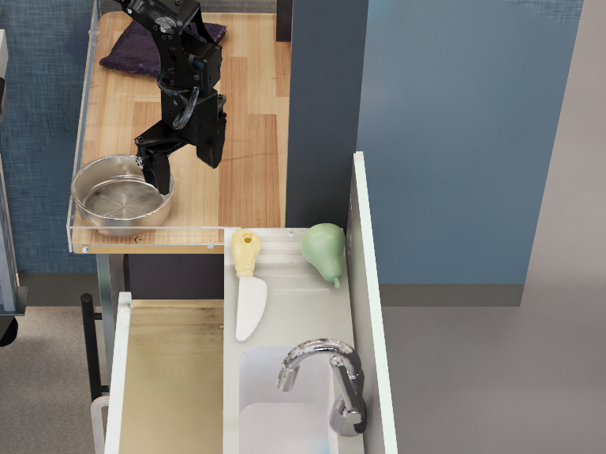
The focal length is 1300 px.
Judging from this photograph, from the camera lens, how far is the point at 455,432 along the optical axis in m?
1.72

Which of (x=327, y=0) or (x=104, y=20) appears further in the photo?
(x=104, y=20)

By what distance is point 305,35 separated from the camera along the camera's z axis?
106.1 centimetres

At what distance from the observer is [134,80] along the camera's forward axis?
1.40m

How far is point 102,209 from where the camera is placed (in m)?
1.24

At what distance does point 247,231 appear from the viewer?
1.18 m

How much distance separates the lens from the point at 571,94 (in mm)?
2281

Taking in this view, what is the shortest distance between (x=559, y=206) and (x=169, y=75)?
1.11 meters

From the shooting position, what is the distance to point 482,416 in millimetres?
1738

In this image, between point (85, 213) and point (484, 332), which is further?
point (484, 332)

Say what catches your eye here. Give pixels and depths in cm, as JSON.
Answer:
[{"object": "yellow handled knife", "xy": [245, 243], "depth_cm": 116.9}, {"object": "green toy pear", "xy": [320, 236], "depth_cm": 114.4}]

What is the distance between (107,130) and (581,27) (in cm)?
134.9

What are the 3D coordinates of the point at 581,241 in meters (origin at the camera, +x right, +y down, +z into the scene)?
(0.430, 0.022, 2.001)

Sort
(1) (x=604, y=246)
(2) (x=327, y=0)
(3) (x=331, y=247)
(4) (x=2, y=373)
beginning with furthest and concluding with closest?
(1) (x=604, y=246), (4) (x=2, y=373), (3) (x=331, y=247), (2) (x=327, y=0)

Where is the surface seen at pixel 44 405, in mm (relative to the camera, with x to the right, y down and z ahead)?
(-342, 237, 1721)

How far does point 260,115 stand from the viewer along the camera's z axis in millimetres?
1363

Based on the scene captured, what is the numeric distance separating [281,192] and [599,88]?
1178 mm

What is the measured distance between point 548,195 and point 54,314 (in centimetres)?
80.2
